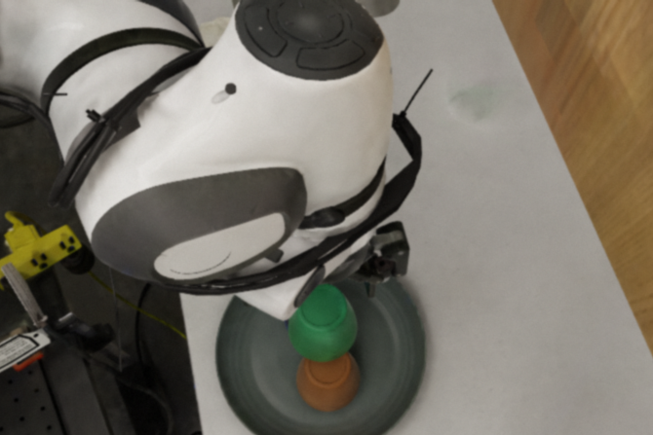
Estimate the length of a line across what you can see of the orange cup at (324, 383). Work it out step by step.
Physical span ≈ 7.5 cm
Opposite edges: (297, 387), (360, 378)
Span in pixels = sqrt((360 - 297)^2 + (387 - 378)^2) = 64 px
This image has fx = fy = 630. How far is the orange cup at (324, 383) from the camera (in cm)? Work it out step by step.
Distance from the camera = focal length * physical span / span in pixels = 630 * 7.5 / 64 = 73.8 cm
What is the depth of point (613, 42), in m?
0.258
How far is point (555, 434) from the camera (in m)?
0.747
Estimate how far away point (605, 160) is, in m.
0.283
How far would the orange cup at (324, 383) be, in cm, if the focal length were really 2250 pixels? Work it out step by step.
Distance from the camera = focal length * physical span / span in pixels = 2250 * 7.5 / 64 = 263.7 cm
